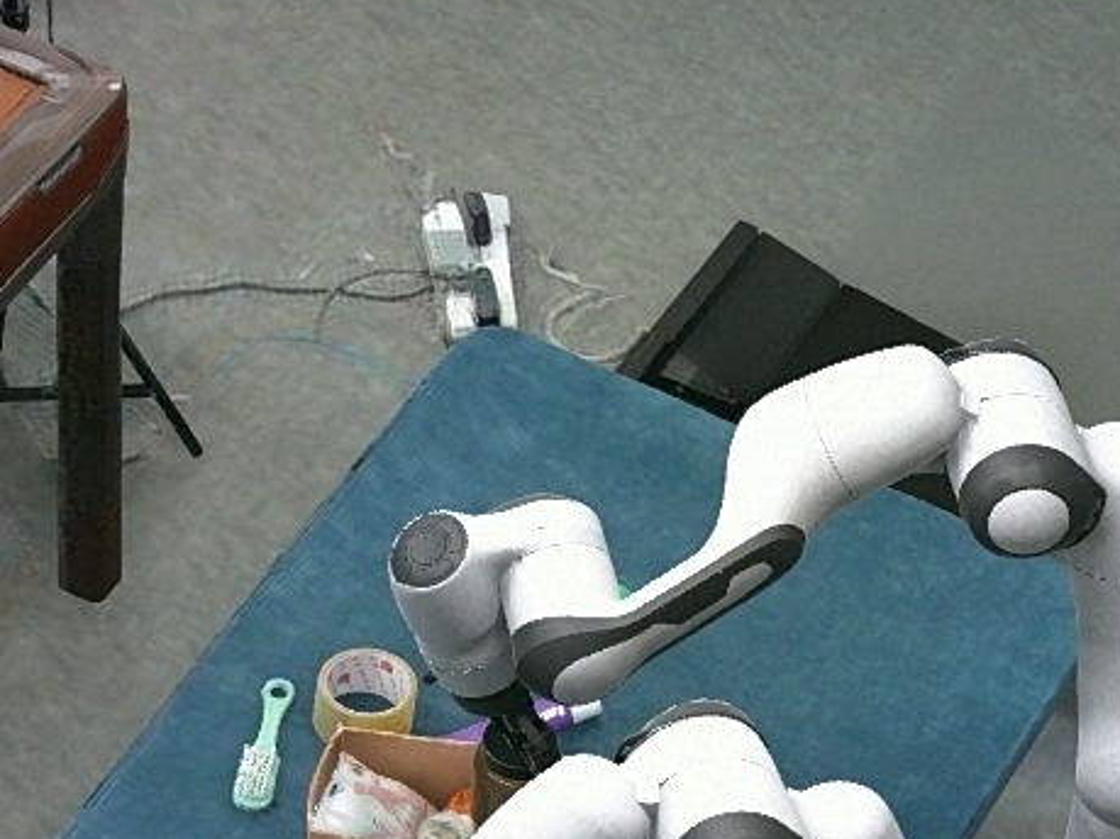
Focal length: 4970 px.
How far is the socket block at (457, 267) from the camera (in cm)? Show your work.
True size ≈ 10.1 cm
Edges: (429, 270), (509, 264)
Apparent size = sqrt((509 - 429)^2 + (270 - 264)^2) = 80 px
Depth = focal length * true size / apparent size = 4970 * 10.1 / 80 = 627.5 cm
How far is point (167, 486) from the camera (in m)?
5.919
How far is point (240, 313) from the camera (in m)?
6.147
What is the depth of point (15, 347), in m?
6.059
